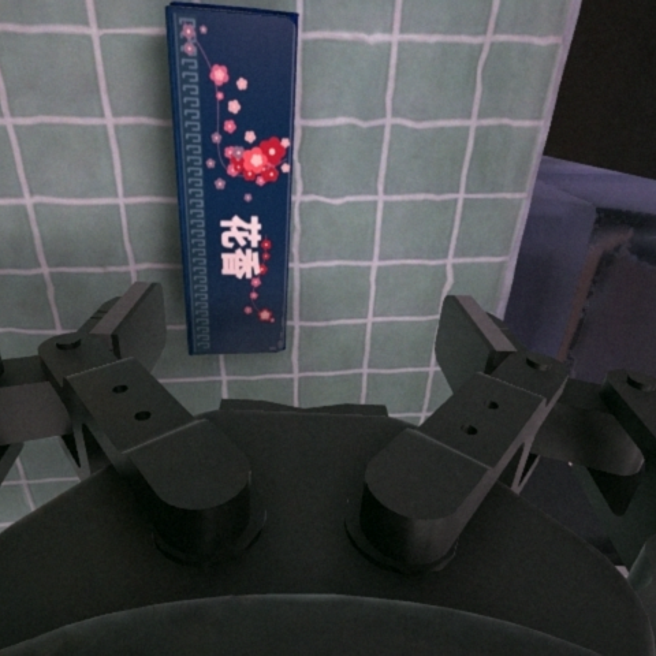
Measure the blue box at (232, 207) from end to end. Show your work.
Physical span ≈ 16.0 cm
Opposite edges: (232, 5), (232, 353)
Apparent span = 353 - 5 = 348 px
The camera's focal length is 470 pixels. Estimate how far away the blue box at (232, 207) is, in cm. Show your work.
Depth = focal length · physical span / apparent span = 470 · 16.0 / 348 = 21.6 cm
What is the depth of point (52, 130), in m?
0.24
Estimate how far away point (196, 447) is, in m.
0.06
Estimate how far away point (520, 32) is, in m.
0.24
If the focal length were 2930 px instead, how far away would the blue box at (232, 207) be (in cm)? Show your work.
Depth = focal length · physical span / apparent span = 2930 · 16.0 / 348 = 134.7 cm
